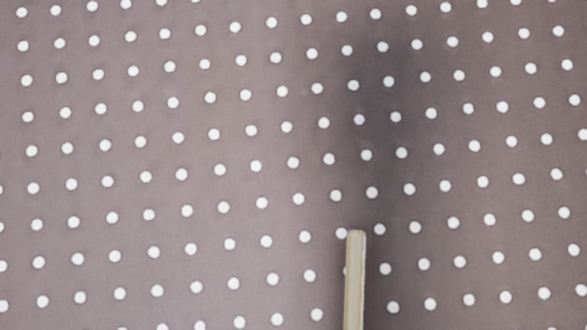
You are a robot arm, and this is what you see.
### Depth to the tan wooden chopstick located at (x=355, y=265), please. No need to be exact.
19 centimetres.

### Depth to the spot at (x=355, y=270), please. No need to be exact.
19 centimetres.

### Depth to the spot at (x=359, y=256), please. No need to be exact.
19 centimetres.

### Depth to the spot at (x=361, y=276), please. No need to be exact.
19 centimetres.

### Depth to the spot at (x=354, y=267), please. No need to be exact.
19 centimetres.

